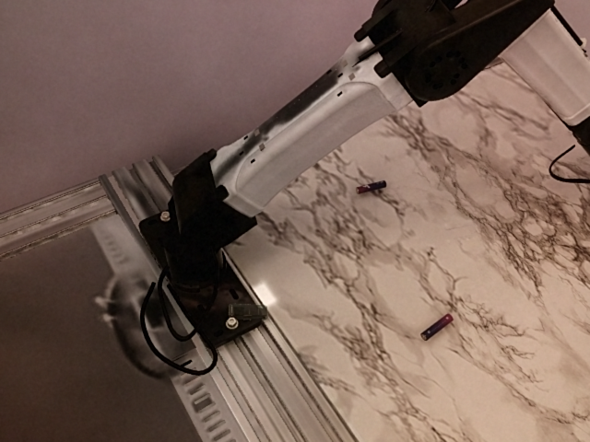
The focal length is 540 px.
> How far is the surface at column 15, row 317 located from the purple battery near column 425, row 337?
Roughly 45.6 cm.
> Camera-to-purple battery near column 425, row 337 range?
That's 60.0 cm.
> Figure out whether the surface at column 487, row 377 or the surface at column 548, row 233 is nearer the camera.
The surface at column 487, row 377 sits closer.
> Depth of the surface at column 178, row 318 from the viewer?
Depth: 61.3 cm.
